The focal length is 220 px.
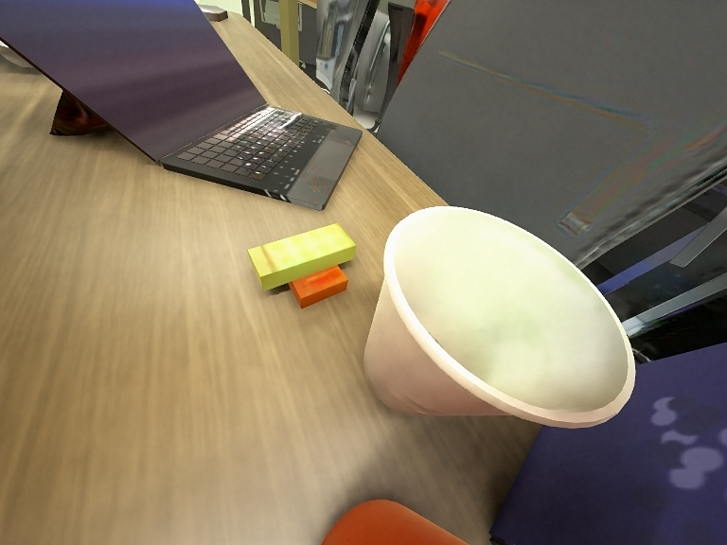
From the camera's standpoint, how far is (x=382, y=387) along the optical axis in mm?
128

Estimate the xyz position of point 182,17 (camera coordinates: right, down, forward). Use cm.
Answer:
(-25.9, -36.4, 31.0)

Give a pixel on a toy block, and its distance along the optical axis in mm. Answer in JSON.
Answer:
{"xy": [314, 254], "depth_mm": 175}

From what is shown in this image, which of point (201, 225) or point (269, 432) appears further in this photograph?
point (201, 225)

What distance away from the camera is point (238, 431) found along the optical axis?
4.95 inches

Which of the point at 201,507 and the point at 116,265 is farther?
the point at 116,265

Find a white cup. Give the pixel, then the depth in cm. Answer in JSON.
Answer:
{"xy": [507, 333], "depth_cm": 12.7}

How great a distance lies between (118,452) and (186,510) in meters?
0.05

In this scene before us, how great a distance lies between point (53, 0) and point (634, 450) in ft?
1.78

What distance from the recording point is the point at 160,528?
0.10 m

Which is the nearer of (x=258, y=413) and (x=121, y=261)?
(x=258, y=413)

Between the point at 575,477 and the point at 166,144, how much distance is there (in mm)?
459

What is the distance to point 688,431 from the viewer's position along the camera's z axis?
91 millimetres

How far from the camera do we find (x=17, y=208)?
18.9cm

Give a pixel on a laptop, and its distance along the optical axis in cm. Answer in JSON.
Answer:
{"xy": [105, 58], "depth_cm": 22.8}

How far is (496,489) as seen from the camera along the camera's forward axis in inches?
5.19

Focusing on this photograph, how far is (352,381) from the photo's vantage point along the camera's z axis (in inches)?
6.07

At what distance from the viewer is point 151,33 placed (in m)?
0.27

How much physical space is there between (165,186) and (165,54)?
0.638 feet

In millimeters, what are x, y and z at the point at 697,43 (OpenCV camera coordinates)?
(292, -200, 190)
